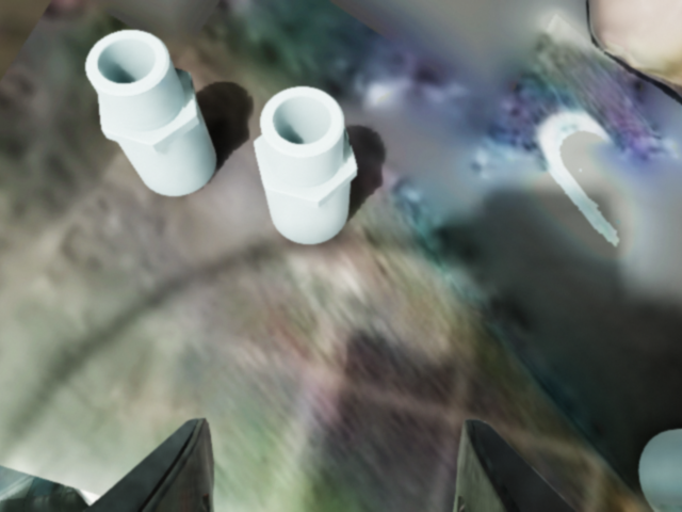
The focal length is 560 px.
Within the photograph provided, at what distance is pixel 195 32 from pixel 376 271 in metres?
0.139

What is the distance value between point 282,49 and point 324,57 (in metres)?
0.019

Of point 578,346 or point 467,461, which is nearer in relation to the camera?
point 467,461

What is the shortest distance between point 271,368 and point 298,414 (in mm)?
19

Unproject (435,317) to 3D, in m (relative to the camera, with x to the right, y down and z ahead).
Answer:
(0.036, 0.023, 0.210)

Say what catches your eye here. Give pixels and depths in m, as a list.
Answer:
- pipe fitting (175, 146): 0.196 m
- pipe adapter (301, 132): 0.189 m

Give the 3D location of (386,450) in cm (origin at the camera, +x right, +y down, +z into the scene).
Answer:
(1.6, 6.7, 19.3)

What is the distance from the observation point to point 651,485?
0.182 m

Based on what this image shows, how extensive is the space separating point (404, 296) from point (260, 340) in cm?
5.6

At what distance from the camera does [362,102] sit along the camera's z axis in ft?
0.802

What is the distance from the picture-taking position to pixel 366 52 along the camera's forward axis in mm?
254

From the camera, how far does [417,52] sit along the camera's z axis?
255mm

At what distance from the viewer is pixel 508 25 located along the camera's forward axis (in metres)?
0.262

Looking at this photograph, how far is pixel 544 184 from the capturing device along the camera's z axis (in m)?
0.232

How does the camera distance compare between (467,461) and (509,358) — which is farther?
(509,358)

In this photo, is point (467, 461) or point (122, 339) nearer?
point (467, 461)

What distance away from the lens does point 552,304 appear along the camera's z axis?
0.213 metres

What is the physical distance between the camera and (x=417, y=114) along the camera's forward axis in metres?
0.243
